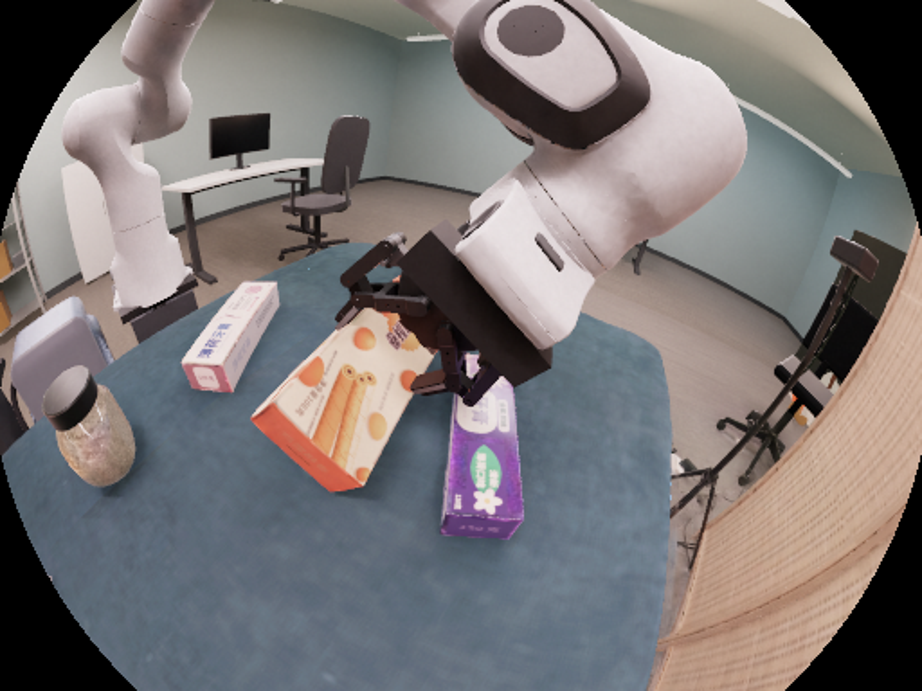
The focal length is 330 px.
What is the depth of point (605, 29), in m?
0.09
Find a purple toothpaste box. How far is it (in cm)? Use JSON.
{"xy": [488, 432], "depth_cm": 26.9}
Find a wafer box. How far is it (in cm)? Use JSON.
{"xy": [343, 439], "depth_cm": 21.8}
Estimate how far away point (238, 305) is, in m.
0.37
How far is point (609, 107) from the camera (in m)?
0.11
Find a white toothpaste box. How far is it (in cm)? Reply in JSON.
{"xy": [218, 371], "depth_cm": 28.0}
